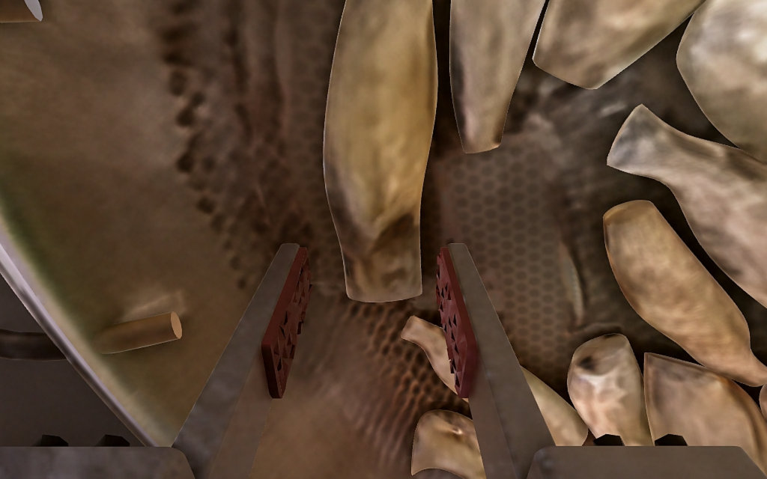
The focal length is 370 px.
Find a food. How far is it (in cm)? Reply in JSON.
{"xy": [399, 56], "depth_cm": 9.7}
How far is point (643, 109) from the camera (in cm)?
9.8
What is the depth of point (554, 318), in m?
0.150
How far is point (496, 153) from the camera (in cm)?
12.4
